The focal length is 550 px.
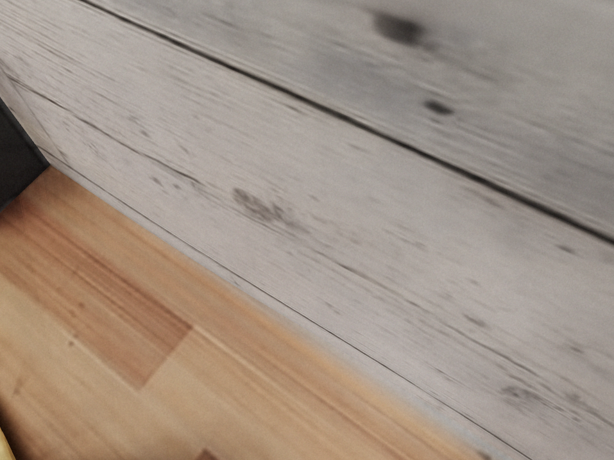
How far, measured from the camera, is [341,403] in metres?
0.182

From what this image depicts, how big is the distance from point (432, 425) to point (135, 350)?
105 mm

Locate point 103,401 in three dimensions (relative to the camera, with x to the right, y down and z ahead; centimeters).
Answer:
(-7.1, 6.0, 18.5)

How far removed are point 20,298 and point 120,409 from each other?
6.3 cm

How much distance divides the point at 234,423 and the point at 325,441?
0.031 metres

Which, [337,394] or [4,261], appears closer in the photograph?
[337,394]

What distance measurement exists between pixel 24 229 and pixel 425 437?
176 mm

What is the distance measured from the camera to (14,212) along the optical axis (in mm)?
228

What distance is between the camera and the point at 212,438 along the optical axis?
0.177 metres

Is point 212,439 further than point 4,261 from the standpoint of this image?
No

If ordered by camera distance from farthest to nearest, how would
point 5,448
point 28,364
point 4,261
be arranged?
point 4,261, point 28,364, point 5,448

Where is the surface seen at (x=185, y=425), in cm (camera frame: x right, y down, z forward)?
(-4.1, 6.5, 18.0)

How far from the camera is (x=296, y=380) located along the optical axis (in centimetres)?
18.6

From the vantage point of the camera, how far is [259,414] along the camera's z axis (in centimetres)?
18.1

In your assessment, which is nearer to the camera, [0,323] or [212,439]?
[212,439]

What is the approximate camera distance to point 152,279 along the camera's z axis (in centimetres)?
20.8

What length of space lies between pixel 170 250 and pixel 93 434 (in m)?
0.073

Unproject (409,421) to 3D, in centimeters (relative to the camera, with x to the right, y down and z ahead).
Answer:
(3.3, 6.2, 17.8)

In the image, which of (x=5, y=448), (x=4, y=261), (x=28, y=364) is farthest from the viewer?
(x=4, y=261)

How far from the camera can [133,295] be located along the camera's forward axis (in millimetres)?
205

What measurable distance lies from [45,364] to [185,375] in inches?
2.08

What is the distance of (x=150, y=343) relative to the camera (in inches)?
7.69

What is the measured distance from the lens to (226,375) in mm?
188
